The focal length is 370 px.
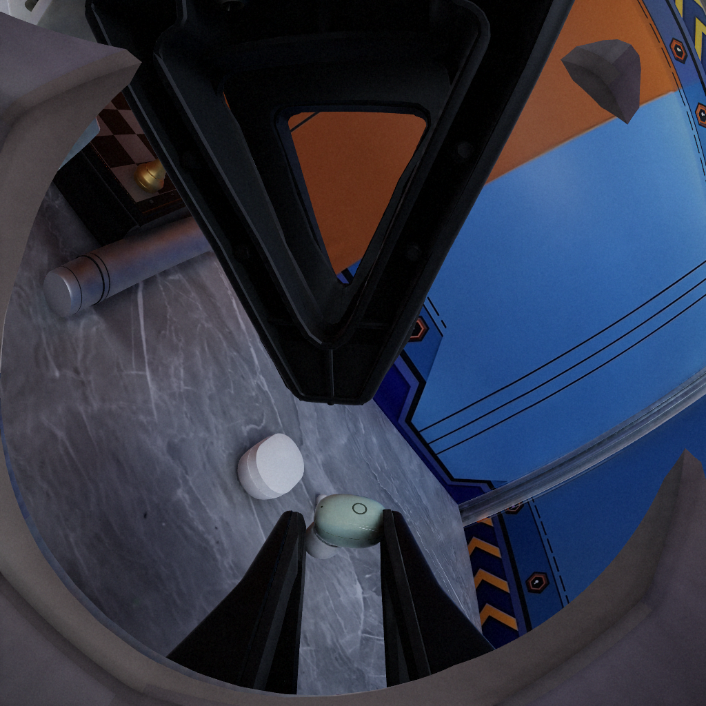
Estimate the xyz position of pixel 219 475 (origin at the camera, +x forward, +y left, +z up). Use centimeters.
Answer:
(22.8, 9.0, -8.3)

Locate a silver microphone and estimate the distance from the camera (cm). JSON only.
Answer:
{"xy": [137, 251], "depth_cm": 20.8}

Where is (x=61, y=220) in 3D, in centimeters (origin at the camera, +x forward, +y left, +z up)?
(19.0, 20.6, 9.4)

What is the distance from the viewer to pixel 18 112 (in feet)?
0.032

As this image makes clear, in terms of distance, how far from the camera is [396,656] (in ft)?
0.236

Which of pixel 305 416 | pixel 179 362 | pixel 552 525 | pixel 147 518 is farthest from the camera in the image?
pixel 552 525

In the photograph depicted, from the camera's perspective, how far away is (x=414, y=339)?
0.566 metres

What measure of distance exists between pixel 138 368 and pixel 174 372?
0.031m

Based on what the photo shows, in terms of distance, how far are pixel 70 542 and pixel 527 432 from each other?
28.36 inches

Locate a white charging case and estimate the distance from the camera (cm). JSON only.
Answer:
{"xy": [284, 467], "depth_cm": 25.2}

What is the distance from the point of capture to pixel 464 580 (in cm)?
51.8

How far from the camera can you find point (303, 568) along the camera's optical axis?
0.091 m

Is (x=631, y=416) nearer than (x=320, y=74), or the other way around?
(x=320, y=74)

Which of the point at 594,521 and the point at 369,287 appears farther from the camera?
the point at 594,521

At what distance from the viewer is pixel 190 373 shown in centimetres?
25.3

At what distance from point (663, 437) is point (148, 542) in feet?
2.853

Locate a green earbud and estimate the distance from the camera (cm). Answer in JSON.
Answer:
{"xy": [360, 529], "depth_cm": 9.0}

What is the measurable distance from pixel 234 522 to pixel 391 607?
0.549 feet

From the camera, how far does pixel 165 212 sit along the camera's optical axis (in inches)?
9.50

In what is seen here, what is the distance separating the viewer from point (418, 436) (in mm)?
662
